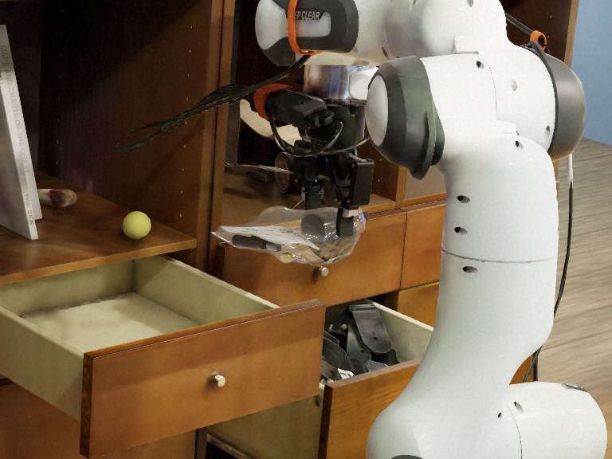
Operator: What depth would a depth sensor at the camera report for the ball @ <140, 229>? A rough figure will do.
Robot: It's 2.2 m away.
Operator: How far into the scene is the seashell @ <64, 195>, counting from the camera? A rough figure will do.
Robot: Looks like 2.3 m.
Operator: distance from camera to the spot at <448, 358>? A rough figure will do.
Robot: Roughly 1.6 m.
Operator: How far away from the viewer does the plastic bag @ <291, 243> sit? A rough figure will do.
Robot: Somewhere near 2.1 m.
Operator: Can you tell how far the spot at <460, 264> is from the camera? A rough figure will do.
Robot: It's 1.6 m away.
